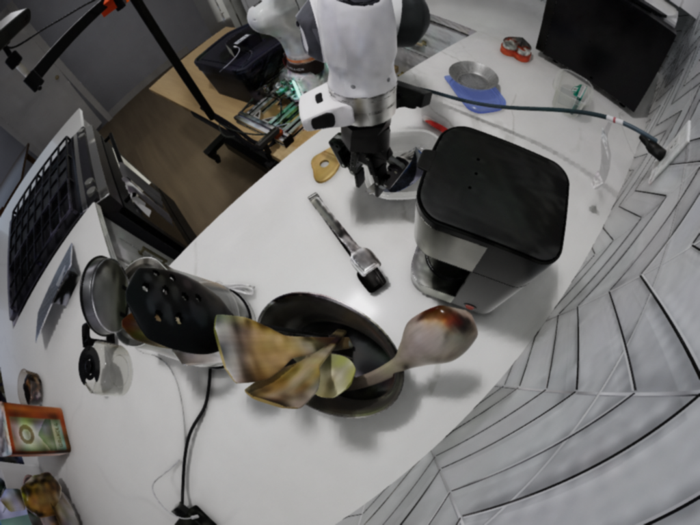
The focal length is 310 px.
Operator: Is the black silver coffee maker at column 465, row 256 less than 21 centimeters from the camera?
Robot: no
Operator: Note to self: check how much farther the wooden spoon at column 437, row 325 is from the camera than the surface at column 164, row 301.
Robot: 6.6 centimeters
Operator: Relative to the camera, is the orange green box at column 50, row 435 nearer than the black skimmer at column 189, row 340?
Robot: no
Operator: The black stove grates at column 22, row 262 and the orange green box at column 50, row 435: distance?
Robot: 74.5 centimeters
